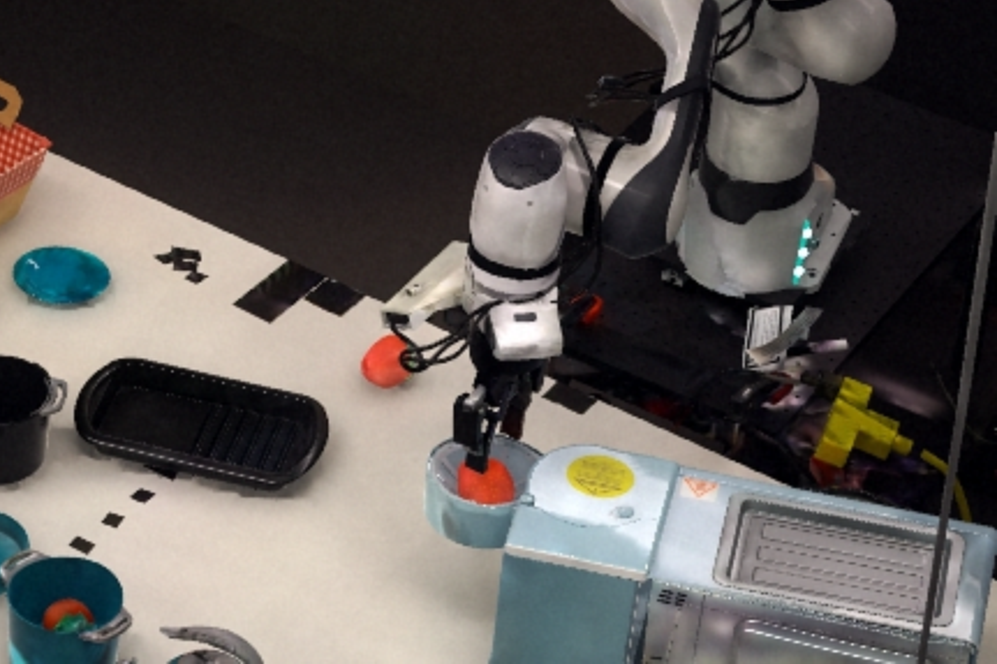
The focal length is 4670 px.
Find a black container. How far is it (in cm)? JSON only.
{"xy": [3, 417], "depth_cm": 478.0}
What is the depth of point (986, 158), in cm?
528.8
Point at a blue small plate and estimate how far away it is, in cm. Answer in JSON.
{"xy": [86, 281], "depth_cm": 499.1}
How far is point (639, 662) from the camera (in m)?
4.530
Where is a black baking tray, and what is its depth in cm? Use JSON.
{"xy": [274, 424], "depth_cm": 482.5}
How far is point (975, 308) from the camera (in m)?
3.035
